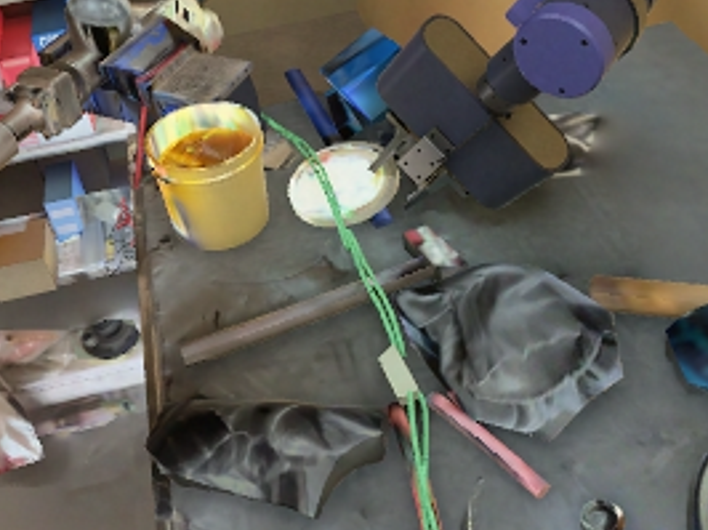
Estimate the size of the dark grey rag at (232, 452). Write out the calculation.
True span ≈ 17.1 cm
Opposite edges: (143, 445), (369, 465)
Span in the image = √((369 − 143)² + (465 − 445)²) = 227 px
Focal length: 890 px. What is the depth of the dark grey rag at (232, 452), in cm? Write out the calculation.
Distance = focal length × true span / span in the image = 890 × 17.1 / 227 = 67.0 cm
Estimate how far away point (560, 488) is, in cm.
62.2
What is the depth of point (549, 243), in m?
0.808
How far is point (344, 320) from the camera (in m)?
0.762
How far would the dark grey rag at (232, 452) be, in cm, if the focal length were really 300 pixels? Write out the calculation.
Distance = focal length × true span / span in the image = 300 × 17.1 / 227 = 22.6 cm
